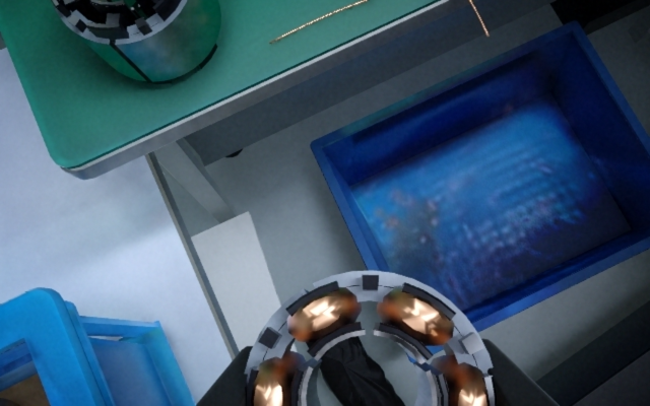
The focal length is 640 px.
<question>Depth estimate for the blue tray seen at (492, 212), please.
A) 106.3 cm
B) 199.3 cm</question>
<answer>A</answer>
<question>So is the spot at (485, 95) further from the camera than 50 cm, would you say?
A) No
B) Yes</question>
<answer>B</answer>
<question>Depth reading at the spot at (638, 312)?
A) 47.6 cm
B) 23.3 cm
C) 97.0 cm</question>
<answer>C</answer>
